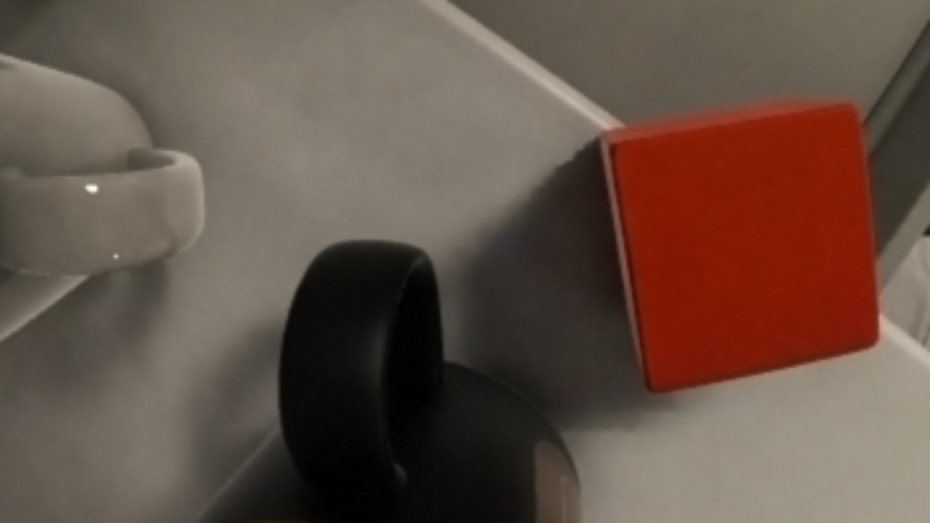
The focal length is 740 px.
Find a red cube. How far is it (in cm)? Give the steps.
Location: (780, 246)
Endpoints: (726, 110), (769, 371)
Size in the image = sqrt((769 - 726)^2 + (371 - 110)^2) = 265 px
True size: about 5.3 cm
Depth = focal length * true size / size in the image = 740 * 5.3 / 265 = 14.8 cm
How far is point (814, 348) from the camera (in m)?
0.137
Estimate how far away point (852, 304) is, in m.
0.136
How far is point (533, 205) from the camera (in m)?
0.184
